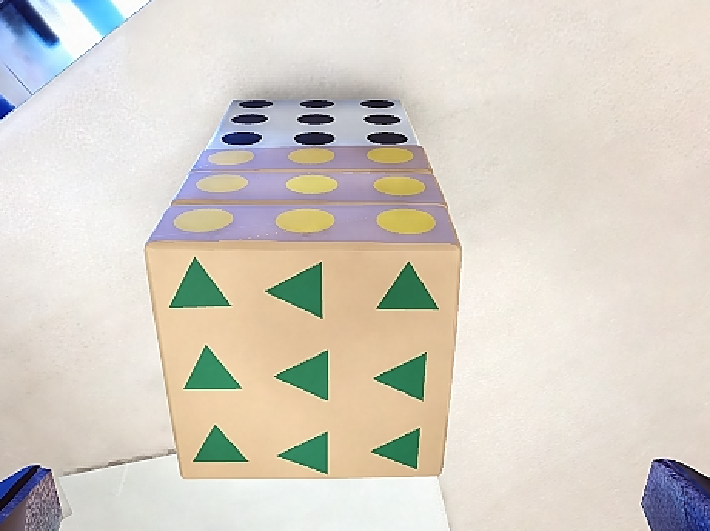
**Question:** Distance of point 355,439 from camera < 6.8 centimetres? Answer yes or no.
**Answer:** No.

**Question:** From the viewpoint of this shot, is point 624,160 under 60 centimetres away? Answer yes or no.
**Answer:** Yes.

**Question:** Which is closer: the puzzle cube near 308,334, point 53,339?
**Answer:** puzzle cube near 308,334

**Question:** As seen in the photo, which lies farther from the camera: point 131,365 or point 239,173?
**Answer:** point 131,365

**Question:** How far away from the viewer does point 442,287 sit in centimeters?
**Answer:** 11.6

